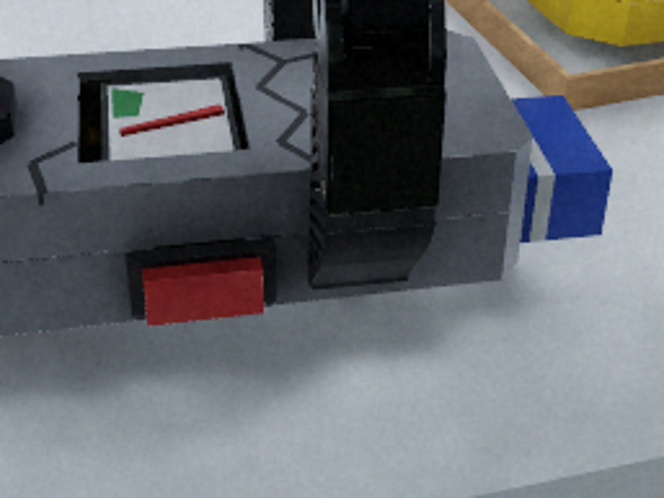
How far are pixel (272, 16) and the grey cover near (42, 202) from each other in m? Round it. Number only. 0.10
What's the camera's distance to the grey cover near (42, 202) in m? Round it. Number only. 0.29
Is pixel (272, 16) more in the foreground than the red button near (241, 282)? No.
Tell me the distance from the viewpoint to pixel (652, 210). (in m) Round it. Number only. 0.42
distance camera pixel (435, 352)
(in m) Round it. Number only. 0.35
